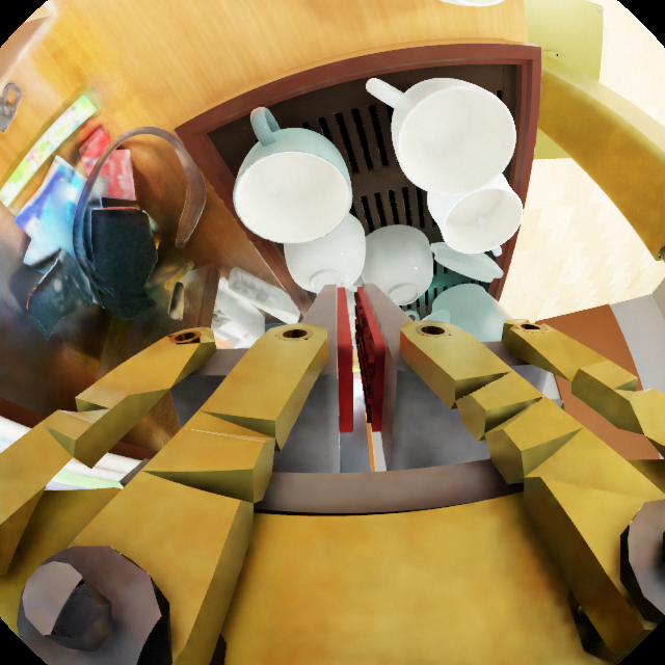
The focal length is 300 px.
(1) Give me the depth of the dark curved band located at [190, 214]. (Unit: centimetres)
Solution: approx. 21.0cm
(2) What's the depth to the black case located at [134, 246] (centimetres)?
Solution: approx. 21.7cm
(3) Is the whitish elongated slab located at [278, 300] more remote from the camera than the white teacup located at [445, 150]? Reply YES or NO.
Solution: YES
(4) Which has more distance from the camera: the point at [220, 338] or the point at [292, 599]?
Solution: the point at [220, 338]
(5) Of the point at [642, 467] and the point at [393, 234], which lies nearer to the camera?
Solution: the point at [642, 467]
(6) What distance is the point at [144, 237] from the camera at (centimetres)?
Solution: approx. 21.8cm
